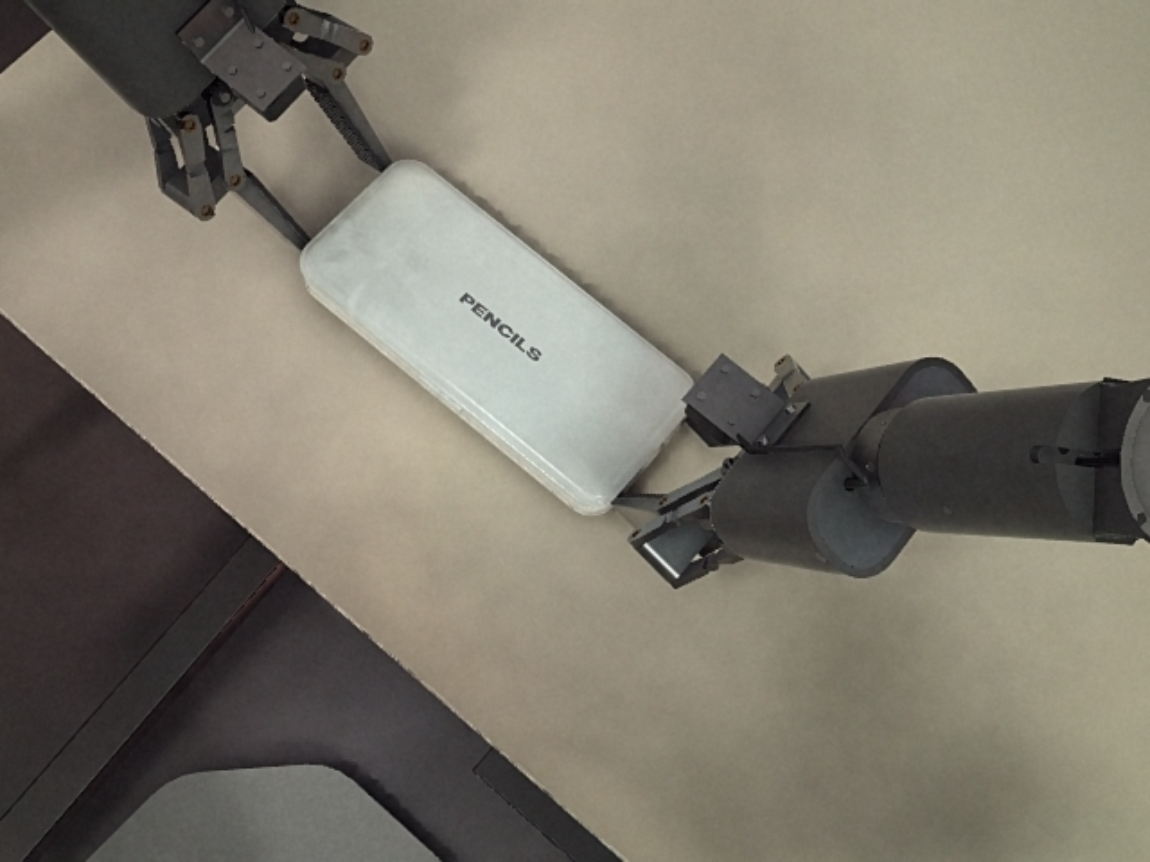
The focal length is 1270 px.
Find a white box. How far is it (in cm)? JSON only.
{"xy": [428, 243], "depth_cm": 64.6}
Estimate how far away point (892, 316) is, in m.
0.697
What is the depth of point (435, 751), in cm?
133.7
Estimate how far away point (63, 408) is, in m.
1.409
